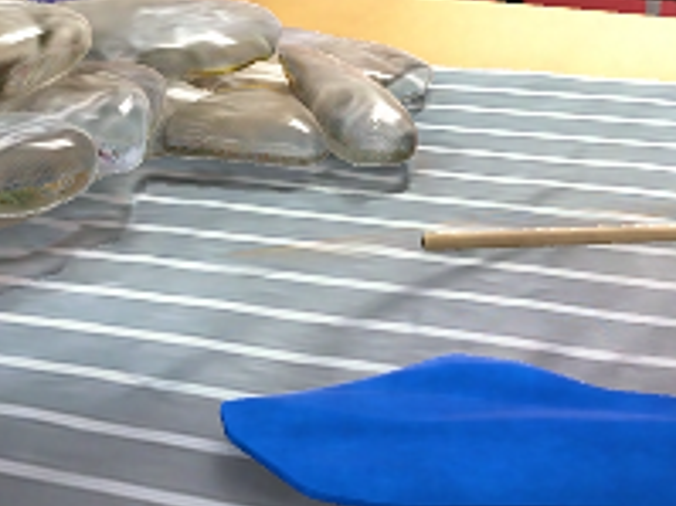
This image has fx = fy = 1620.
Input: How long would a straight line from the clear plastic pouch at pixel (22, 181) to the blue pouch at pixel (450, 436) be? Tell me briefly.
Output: Best guess: 5.7 in.
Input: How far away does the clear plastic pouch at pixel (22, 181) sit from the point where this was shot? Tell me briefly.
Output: Maybe 15.7 in.
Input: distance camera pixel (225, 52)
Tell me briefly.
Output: About 19.0 in from the camera.
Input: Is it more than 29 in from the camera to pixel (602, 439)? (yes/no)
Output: no
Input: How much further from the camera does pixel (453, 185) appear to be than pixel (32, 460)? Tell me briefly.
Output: By about 5.3 in.
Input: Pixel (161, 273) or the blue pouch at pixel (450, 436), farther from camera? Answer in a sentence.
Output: It's pixel (161, 273).
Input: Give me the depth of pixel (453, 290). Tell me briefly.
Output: Maybe 15.1 in.
